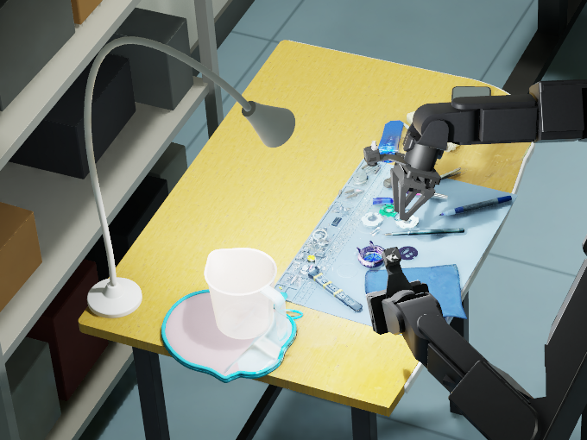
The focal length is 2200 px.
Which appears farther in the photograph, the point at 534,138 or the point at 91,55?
the point at 91,55

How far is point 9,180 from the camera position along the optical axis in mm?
4798

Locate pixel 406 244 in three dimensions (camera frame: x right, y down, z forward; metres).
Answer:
(0.208, 0.045, 4.061)

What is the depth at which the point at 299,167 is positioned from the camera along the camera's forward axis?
425.2 cm

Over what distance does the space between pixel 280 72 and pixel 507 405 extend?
1.322 m

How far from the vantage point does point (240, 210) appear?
13.662 feet

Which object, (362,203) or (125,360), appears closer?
(362,203)

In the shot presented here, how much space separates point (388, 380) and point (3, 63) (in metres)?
1.032

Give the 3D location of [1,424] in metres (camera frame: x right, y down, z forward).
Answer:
(-0.593, 0.414, 4.445)

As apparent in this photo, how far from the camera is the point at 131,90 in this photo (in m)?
4.911

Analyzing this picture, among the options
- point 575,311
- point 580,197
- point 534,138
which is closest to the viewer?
point 575,311

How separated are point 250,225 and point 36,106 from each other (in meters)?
0.512

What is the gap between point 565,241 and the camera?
534.1 cm

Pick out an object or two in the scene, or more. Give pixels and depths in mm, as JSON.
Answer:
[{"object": "translucent measuring jug", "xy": [246, 273], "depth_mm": 3917}]

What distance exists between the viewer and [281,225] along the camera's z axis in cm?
412.5

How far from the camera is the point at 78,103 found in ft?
15.584

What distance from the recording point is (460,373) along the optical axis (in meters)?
3.446

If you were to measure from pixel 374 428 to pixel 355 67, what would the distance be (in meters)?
0.905
